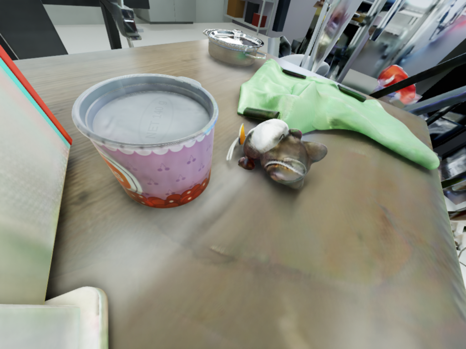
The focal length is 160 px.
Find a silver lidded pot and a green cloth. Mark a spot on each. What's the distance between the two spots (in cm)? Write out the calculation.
Silver lidded pot: at (219, 36), depth ≈ 28.3 cm
Green cloth: at (308, 109), depth ≈ 17.4 cm
Difference in the image plane ≈ 20.1 cm
Depth difference = 28.3 − 17.4 = 10.9 cm
Straight-line distance = √(difference in the image plane² + depth difference²) = √(20.1² + 10.9²) = 22.9 cm
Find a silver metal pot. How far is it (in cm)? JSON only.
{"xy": [241, 54], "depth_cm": 27.3}
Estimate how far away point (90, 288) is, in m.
0.07
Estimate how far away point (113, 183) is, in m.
0.11
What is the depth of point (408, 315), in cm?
9.2
